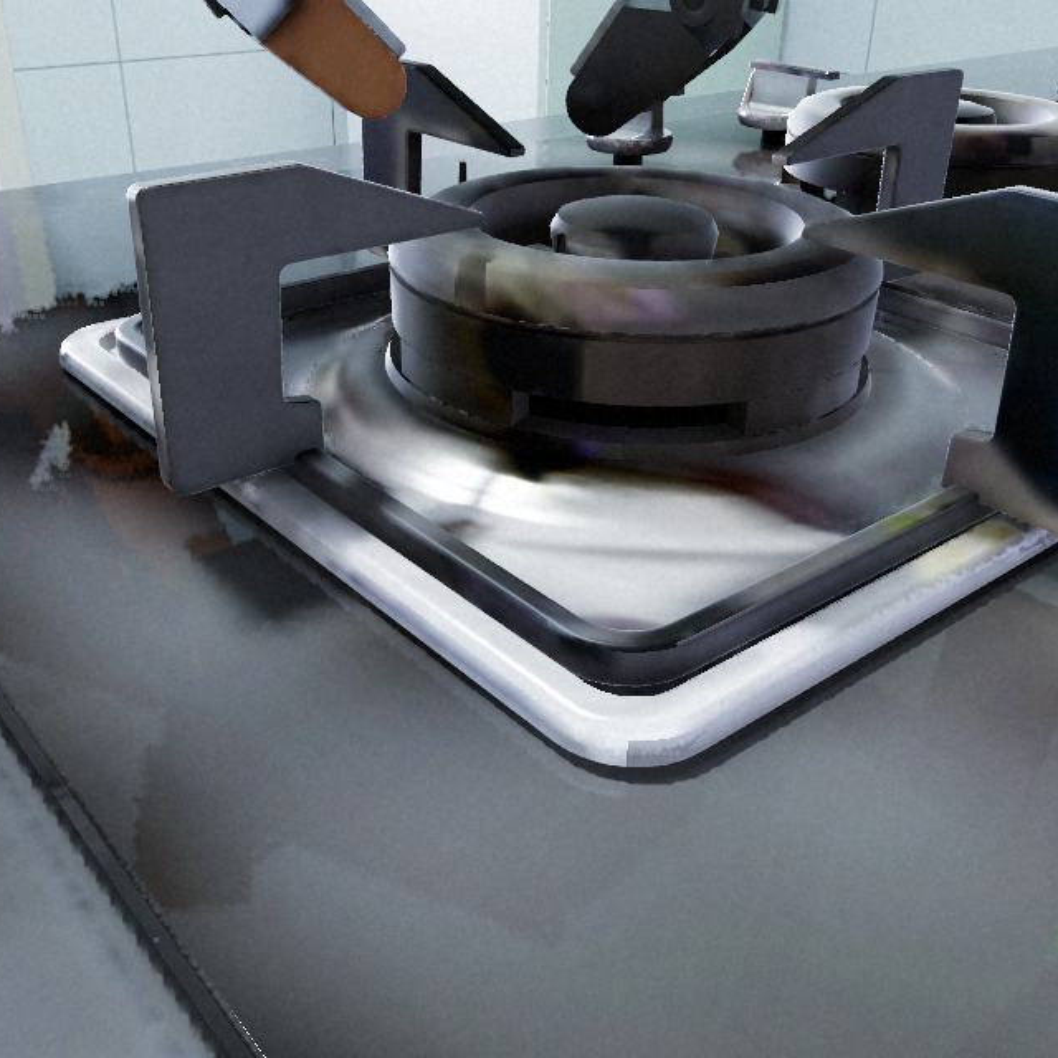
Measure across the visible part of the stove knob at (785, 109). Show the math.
Actual size ≈ 3.4 cm
Endpoints: (780, 145), (793, 64)
Size in pixels = √((793 - 780)² + (145 - 64)²) = 82 px
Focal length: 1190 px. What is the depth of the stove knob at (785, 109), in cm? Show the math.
Depth = focal length · actual size / size in pixels = 1190 · 3.4 / 82 = 49.3 cm
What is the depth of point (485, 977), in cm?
13.1
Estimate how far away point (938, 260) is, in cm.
20.6
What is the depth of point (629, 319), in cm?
21.8
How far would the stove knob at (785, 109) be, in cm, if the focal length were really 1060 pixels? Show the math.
Depth = focal length · actual size / size in pixels = 1060 · 3.4 / 82 = 44.0 cm
